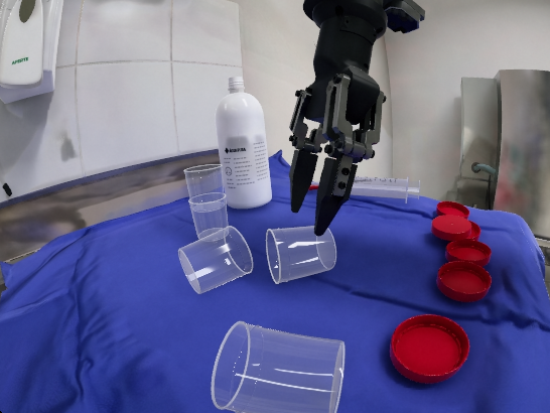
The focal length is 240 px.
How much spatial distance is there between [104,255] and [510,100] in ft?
4.799

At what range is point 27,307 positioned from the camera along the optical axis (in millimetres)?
145

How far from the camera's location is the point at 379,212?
338mm

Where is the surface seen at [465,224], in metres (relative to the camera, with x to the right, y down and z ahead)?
(0.224, 0.023, 0.222)

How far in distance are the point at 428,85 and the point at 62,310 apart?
1952 millimetres

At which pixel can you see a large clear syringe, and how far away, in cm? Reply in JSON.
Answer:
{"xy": [379, 188], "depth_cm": 35.3}

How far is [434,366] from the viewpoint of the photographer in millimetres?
99

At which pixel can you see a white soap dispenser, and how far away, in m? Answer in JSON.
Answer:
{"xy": [33, 79], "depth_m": 0.165}

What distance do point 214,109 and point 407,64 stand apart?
1575 millimetres

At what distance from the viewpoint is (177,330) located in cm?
15.6

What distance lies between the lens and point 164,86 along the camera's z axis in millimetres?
416

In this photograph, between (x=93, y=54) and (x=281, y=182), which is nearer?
(x=93, y=54)

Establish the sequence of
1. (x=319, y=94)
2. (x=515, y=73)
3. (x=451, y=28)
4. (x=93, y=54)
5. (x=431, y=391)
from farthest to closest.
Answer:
(x=451, y=28), (x=515, y=73), (x=93, y=54), (x=319, y=94), (x=431, y=391)

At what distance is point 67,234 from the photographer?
318 millimetres

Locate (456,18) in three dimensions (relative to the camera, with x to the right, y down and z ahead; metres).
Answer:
(1.243, -1.262, 0.939)

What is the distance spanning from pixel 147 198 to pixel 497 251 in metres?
0.567

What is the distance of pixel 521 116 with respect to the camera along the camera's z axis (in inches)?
24.08

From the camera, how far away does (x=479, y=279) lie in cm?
15.6

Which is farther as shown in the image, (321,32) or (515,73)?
(515,73)
